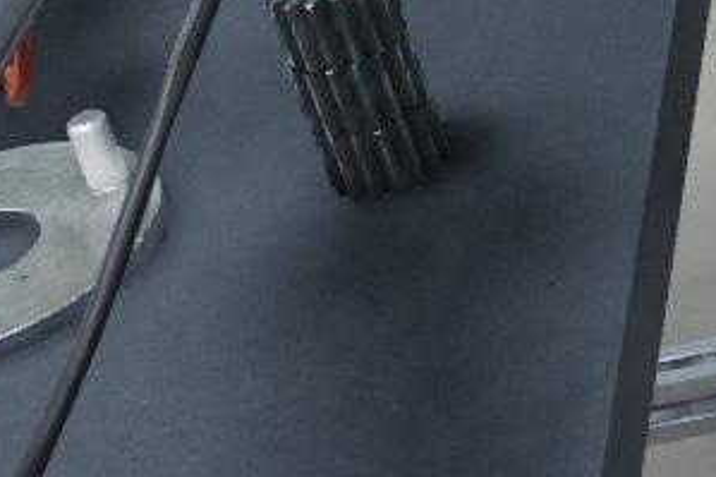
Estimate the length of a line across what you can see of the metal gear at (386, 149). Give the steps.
Physical size ~ 4.2 cm
Edge pixels: (328, 176), (442, 125)
Size in pixels = sqrt((442 - 328)**2 + (176 - 125)**2) = 125 px
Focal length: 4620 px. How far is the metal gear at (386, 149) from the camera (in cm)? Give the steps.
Distance = focal length * physical size / size in pixels = 4620 * 4.2 / 125 = 155.2 cm
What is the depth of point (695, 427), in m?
2.617
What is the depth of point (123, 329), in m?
1.526
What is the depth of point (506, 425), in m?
1.397
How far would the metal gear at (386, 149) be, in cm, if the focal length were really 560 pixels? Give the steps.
Distance = focal length * physical size / size in pixels = 560 * 4.2 / 125 = 18.8 cm
